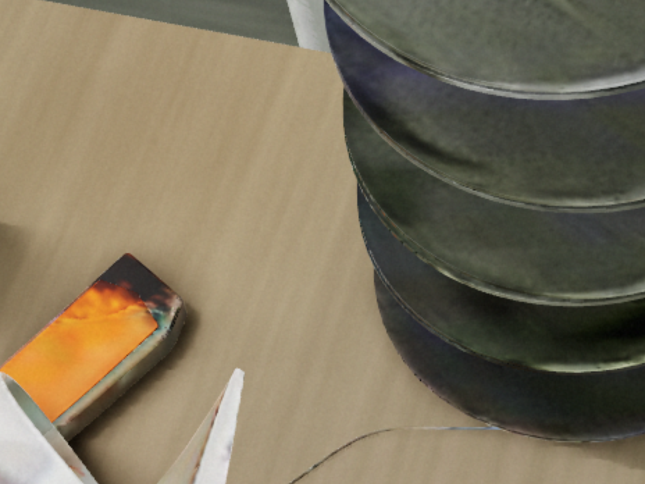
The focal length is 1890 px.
Operator: does the long orange box at <96, 374> sit further than 1200 millimeters away from the lens
Answer in JSON.
Robot: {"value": false}
Operator: How far from the camera would you say the filament spool at <544, 340> is? Answer in millimetres. Answer in JSON.
Robot: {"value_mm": 835}
Operator: What's the z-distance of the point at <332, 167> from the camera? Answer in millimetres. Answer in JSON.
Robot: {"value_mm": 982}
Operator: Distance from the long orange box at <96, 374> to the filament spool at <544, 340>? Answer in millimetres. Answer in JSON.
Robot: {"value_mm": 224}
Operator: Can you measure the white controller at <24, 473> to the point at <57, 0>? Answer in millimetres. Answer in JSON.
Robot: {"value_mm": 1240}
Operator: Need depth of the white controller at <24, 473> from the camera. Answer in millimetres. Answer in JSON.
Robot: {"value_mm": 810}
